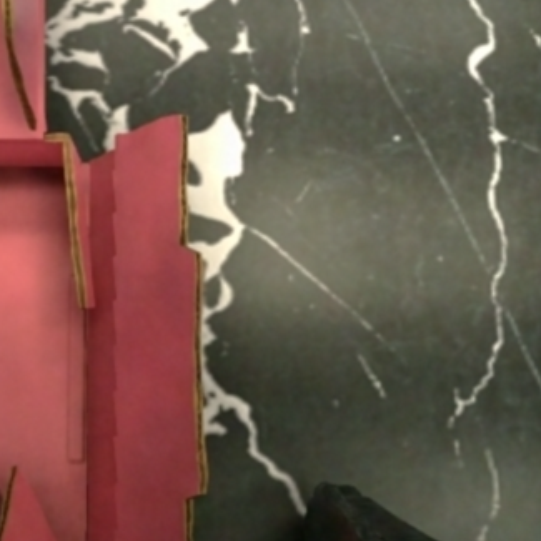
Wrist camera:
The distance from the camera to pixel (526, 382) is 16 centimetres.
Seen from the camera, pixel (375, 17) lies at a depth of 16 centimetres.
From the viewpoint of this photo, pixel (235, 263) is 15 centimetres away.
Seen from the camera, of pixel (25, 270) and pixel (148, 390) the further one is pixel (25, 270).
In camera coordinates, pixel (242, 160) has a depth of 15 centimetres.
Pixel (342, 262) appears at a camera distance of 15 centimetres.
